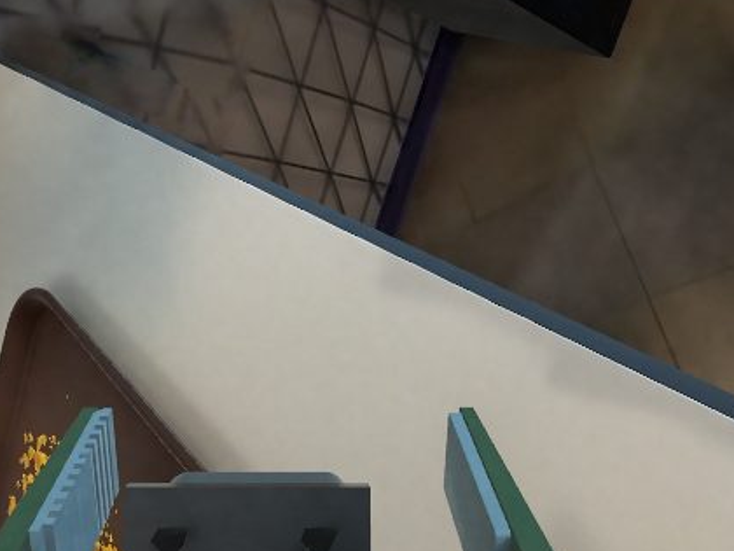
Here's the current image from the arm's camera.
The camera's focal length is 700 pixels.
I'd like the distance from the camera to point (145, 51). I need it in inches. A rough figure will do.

About 31 inches.

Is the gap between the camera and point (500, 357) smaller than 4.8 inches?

No.

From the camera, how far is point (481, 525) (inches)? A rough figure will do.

About 6 inches.

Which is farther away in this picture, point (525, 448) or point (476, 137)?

Point (476, 137).

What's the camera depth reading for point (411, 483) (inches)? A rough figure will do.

About 10 inches.

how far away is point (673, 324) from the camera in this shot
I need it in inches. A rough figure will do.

About 37 inches.

